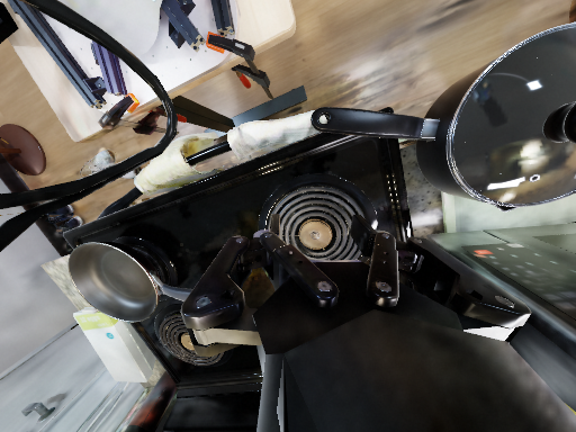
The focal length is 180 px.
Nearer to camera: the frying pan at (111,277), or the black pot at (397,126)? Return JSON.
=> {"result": "black pot"}
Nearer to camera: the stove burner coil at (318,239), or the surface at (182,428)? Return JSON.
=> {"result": "stove burner coil at (318,239)"}
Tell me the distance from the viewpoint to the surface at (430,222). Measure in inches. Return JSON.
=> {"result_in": 14.7}
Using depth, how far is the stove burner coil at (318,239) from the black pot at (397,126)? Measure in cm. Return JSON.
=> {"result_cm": 22.0}
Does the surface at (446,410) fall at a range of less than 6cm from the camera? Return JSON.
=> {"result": true}
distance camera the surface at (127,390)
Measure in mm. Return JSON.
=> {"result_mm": 781}
